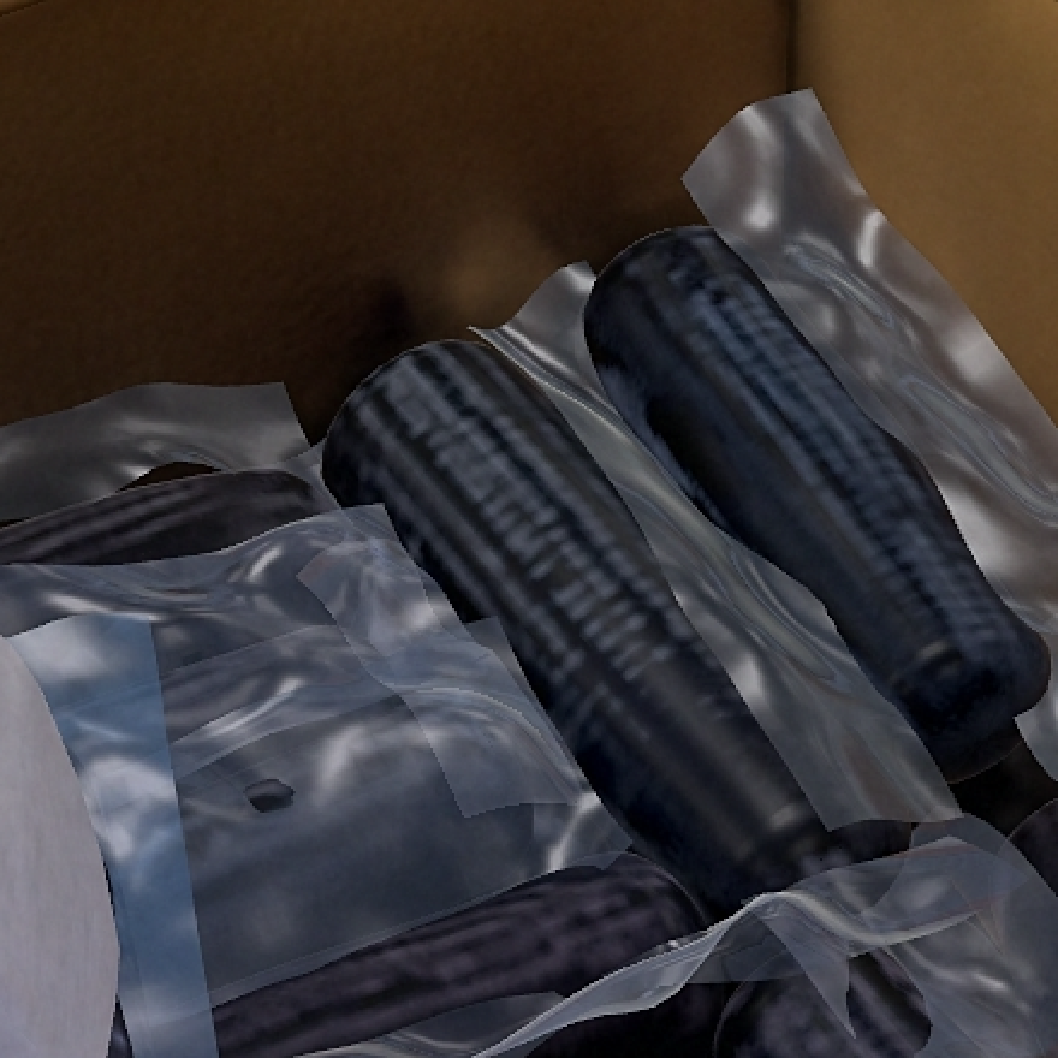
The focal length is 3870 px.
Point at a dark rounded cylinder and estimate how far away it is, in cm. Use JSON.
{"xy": [936, 566], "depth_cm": 71.2}
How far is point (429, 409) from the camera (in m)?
0.751
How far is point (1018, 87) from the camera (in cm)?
68.9
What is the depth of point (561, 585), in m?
0.721
